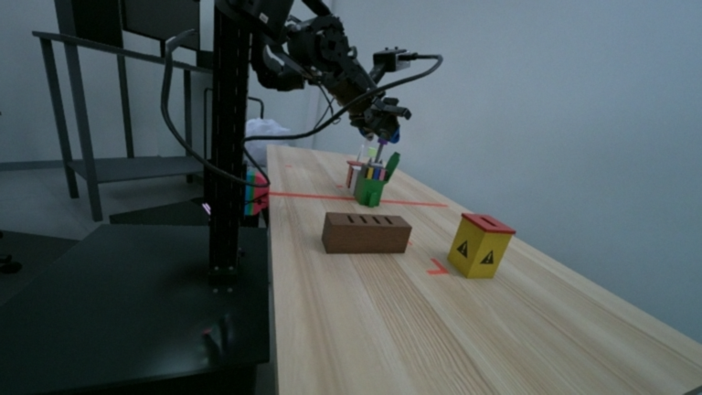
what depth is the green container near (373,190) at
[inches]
25.1
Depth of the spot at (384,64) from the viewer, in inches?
14.4
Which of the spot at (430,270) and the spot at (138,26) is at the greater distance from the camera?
spot at (138,26)
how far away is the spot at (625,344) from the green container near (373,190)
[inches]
19.1
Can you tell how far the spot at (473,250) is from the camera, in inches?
16.0
